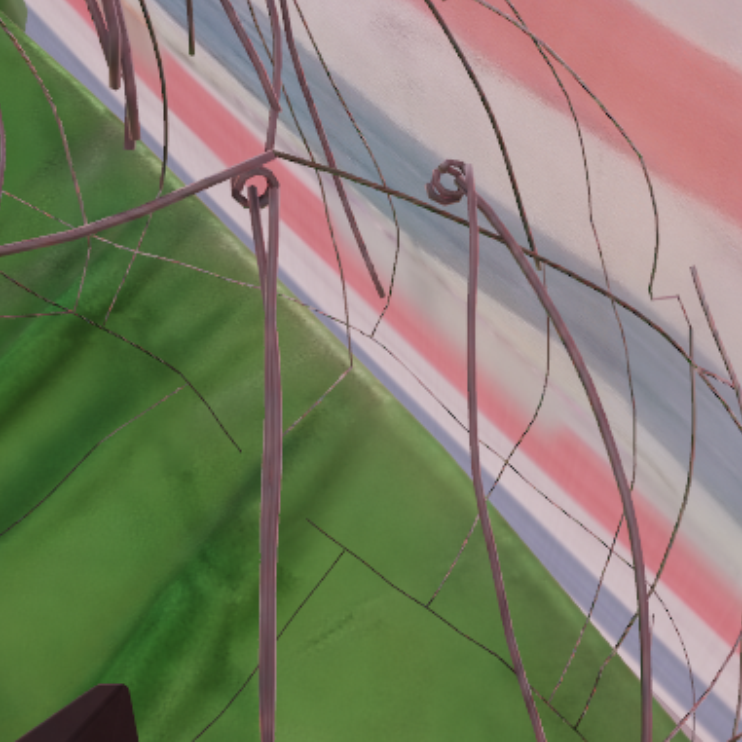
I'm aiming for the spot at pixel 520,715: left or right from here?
right
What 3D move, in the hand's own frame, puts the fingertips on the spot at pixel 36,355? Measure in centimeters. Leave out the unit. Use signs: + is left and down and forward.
[+17.9, +10.7, +32.7]
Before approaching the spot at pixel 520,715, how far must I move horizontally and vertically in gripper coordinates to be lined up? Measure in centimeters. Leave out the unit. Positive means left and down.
[-1.4, +19.3]
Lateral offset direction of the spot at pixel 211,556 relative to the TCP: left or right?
left
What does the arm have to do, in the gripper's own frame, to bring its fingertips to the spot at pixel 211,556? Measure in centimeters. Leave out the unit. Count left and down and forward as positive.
[+9.7, +15.2, +25.1]
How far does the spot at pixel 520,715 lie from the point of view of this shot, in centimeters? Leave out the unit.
38.6
